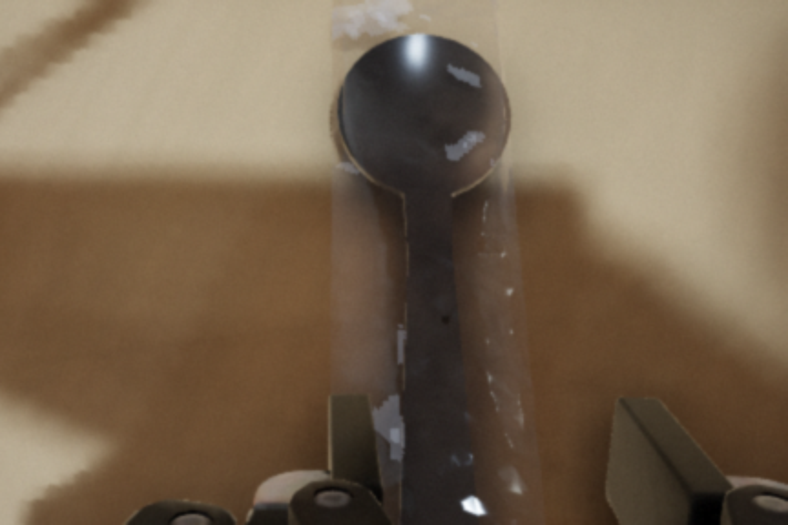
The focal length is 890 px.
gripper centering move for the surface at (785, 290)	2.8 in to the right and 0.8 in up
claw alignment to the surface at (679, 183)	2.0 in to the right and 1.6 in up
horizontal and vertical gripper correction for the surface at (785, 72)	3.3 in to the right and 2.6 in up
